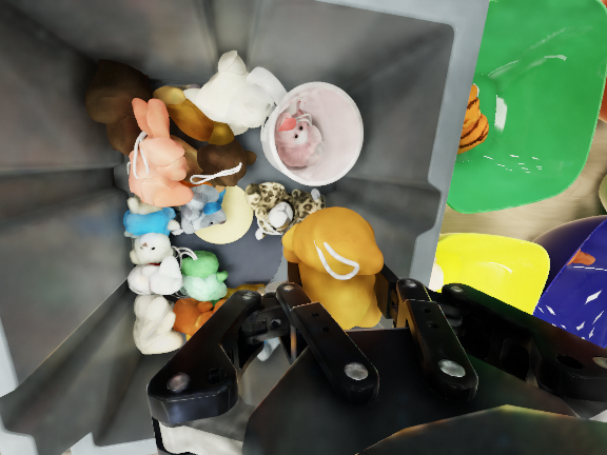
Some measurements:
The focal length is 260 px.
<question>Let me know whether the coral plush rabbit at column 156, row 183 is farther from the camera than 10 cm. True or false?</question>
<answer>true</answer>
<question>Looking at this photo, what's the depth of pixel column 151, row 208? [cm] Leave out the unit.</question>
<answer>24.5</answer>
<question>Figure out whether the white plush animal at column 151, row 276 or pixel column 292, row 284 is nearer the camera.</question>
<answer>pixel column 292, row 284</answer>
<question>How much is the distance from pixel column 334, row 364 to the coral plush rabbit at column 156, row 183? [cm] Leave out the unit.</question>
<answer>18.5</answer>
<question>Can you tell how far the plush bear at column 144, row 234 is from the camera? [cm] Leave out the unit.</question>
<answer>25.0</answer>
